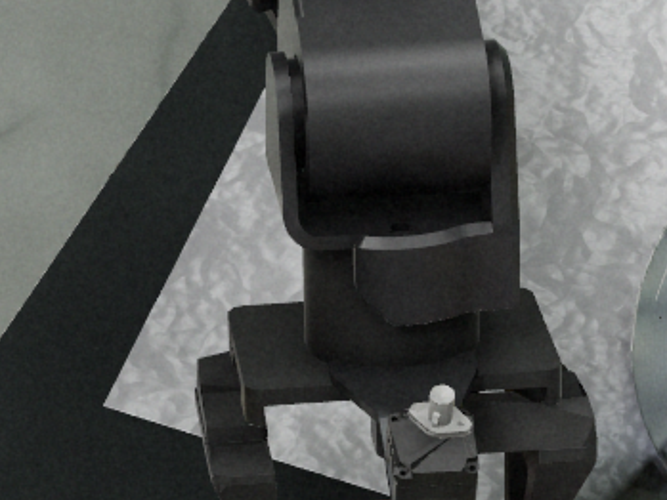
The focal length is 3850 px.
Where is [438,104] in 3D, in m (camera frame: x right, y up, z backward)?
(0.032, 0.045, -1.192)

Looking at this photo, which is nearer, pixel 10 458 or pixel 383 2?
pixel 383 2

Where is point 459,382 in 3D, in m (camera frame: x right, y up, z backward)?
(0.040, -0.042, -1.212)

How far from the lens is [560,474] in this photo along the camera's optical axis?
1243mm

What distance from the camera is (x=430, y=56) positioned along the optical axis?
1.20 m

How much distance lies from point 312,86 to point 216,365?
0.417 ft

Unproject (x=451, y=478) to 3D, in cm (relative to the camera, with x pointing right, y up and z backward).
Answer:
(3.6, -6.9, -115.6)

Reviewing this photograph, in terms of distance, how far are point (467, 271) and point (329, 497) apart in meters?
0.18

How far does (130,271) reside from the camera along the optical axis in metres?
1.45

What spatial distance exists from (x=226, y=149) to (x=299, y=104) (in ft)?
0.99

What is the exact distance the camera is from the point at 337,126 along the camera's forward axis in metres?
1.19

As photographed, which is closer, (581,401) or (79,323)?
(581,401)

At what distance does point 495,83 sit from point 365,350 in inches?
3.75

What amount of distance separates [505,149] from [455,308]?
53 millimetres

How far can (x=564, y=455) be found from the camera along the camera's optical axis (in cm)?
123.8

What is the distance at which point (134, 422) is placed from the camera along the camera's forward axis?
1.39 metres

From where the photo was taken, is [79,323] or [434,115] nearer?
[434,115]

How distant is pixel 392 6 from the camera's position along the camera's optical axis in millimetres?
1209

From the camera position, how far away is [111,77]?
2.10 meters

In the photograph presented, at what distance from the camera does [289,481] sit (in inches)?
53.96

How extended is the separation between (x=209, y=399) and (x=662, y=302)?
0.785 feet
